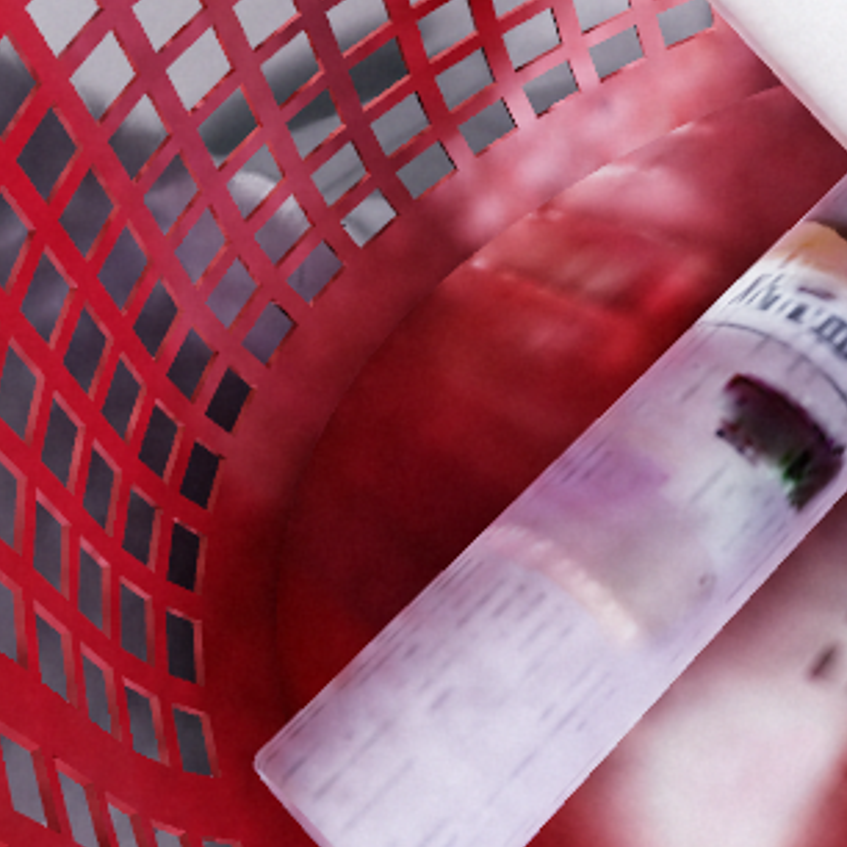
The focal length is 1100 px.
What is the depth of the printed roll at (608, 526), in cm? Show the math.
Physical span ≈ 4.8 cm
Edge pixels: (549, 468), (715, 633)
Span in the image = √((715 - 549)² + (633 - 468)²) = 234 px
Distance from the camera = focal length × physical span / span in the image = 1100 × 4.8 / 234 = 22.6 cm
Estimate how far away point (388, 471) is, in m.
0.314
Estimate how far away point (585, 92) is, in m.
0.361
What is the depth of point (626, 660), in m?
0.216
